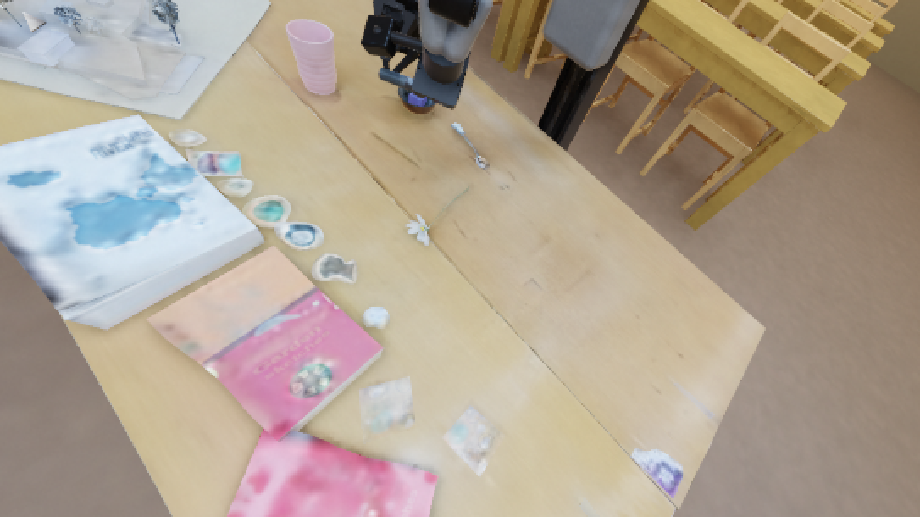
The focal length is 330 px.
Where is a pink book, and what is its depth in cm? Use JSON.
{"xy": [270, 312], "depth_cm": 43.6}
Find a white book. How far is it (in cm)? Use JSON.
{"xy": [155, 221], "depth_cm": 44.0}
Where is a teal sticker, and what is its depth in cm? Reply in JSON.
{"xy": [278, 207], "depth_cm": 53.3}
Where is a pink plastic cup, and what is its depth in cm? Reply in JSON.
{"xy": [300, 34], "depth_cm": 63.4}
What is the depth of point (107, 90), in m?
0.551
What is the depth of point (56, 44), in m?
0.532
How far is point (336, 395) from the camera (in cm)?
42.5
